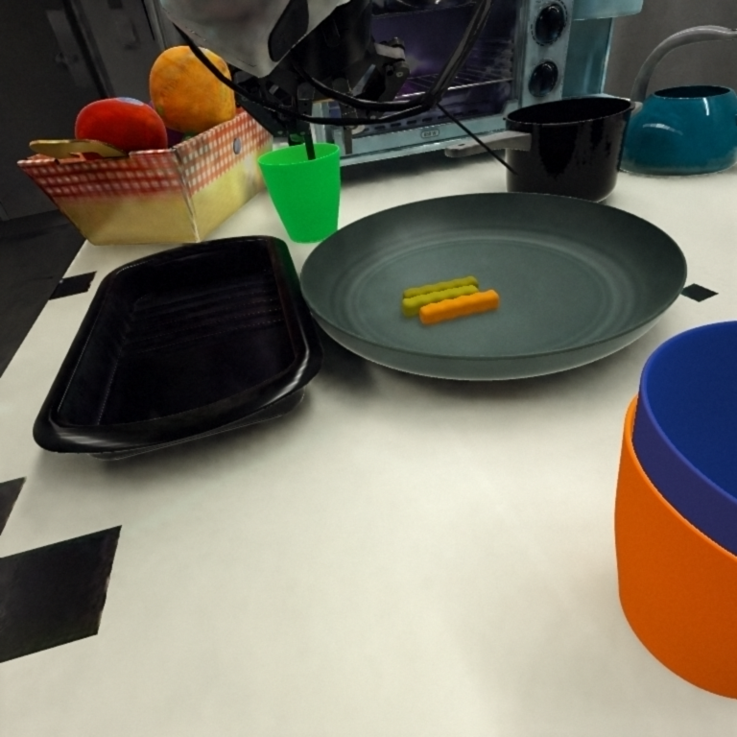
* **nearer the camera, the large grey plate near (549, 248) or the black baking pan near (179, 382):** The black baking pan
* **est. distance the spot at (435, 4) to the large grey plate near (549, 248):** 0.30m
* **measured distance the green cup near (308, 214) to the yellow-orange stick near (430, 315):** 0.20m
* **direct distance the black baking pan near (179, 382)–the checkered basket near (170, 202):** 0.26m
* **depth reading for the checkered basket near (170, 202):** 0.47m
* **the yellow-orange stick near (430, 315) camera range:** 0.30m
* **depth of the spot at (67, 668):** 0.17m
